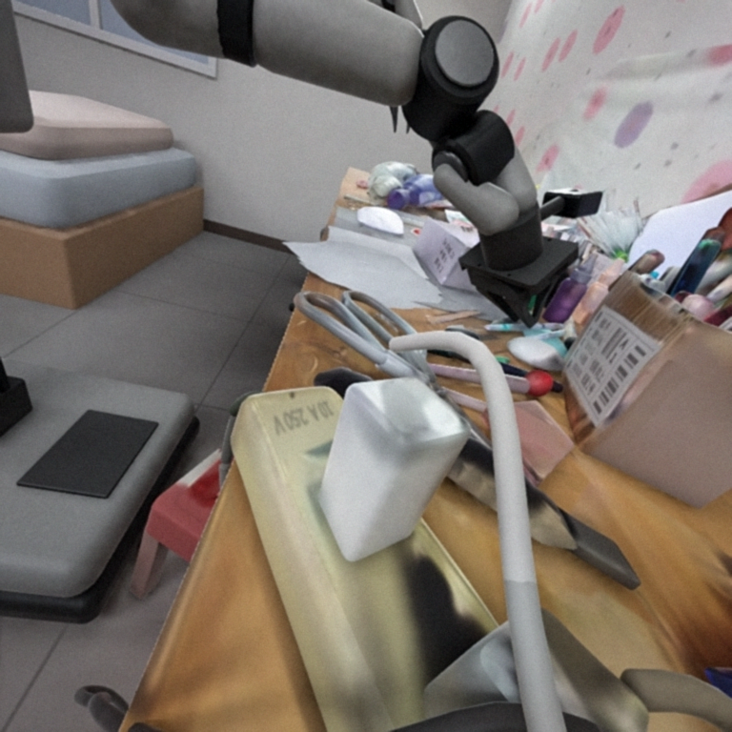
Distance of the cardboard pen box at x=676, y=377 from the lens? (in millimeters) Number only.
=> 221
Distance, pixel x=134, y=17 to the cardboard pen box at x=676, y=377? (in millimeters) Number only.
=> 425
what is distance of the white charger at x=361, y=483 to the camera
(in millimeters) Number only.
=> 108
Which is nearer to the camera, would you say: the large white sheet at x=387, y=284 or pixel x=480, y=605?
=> pixel x=480, y=605
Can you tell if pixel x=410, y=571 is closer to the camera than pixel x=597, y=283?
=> Yep.
